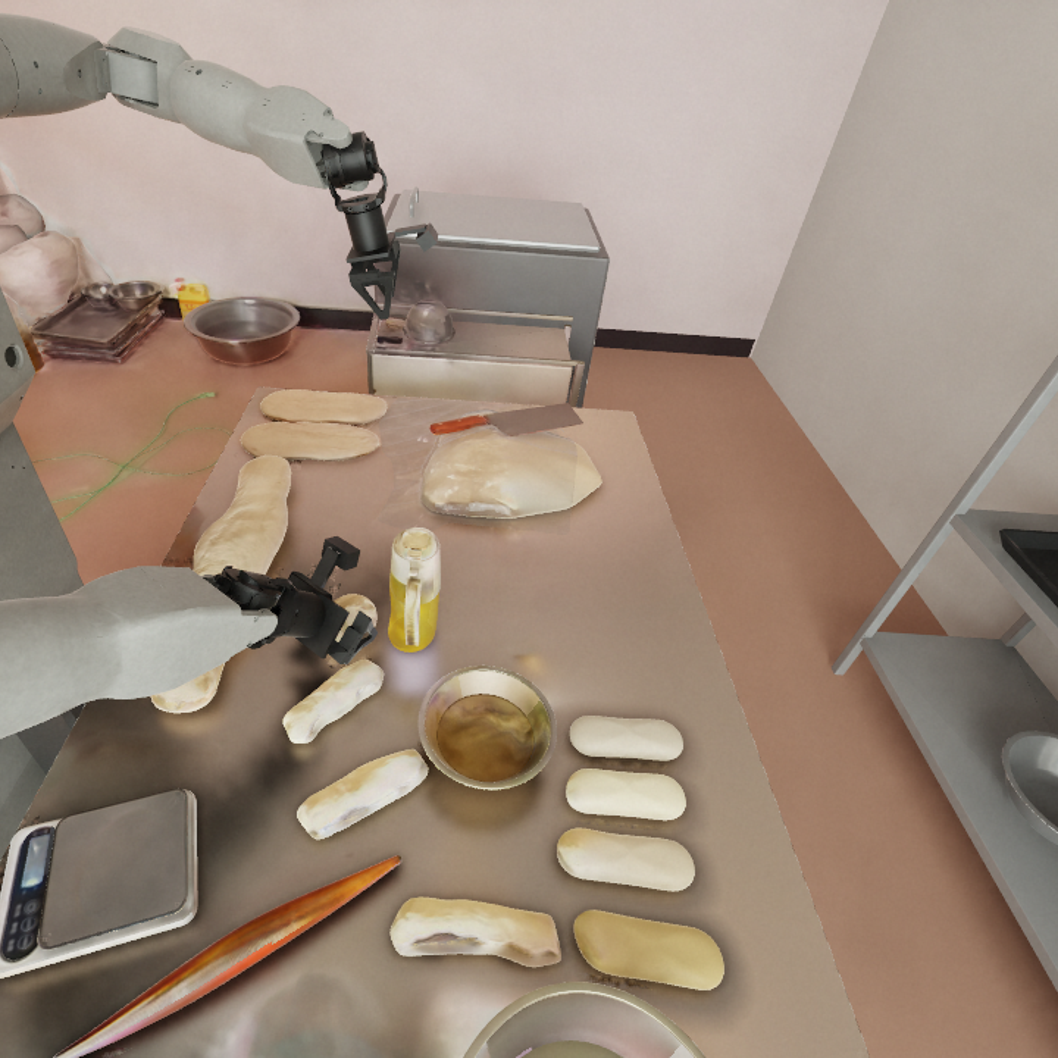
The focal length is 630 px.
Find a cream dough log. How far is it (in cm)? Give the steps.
Pixel: (613, 864)
Edge pixels: (557, 849), (694, 868)
Span in the image = √((694 - 557)² + (868 - 849)²) = 138 px
Real span ≈ 14.3 cm
Distance from the camera = focal length × real span / span in the image = 630 × 14.3 / 138 = 65.3 cm
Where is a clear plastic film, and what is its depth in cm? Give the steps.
Pixel: (429, 472)
Edge pixels: (392, 464), (575, 470)
Span in the image = √((575 - 392)² + (470 - 464)²) = 183 px
Real span ≈ 34.4 cm
Distance from the camera = focal length × real span / span in the image = 630 × 34.4 / 183 = 118.4 cm
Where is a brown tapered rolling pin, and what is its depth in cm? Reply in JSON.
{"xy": [262, 939], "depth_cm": 57.5}
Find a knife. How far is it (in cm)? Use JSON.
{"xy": [560, 419], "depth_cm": 123.6}
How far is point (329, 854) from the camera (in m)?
0.666
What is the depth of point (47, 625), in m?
0.485
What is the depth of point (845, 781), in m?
1.637
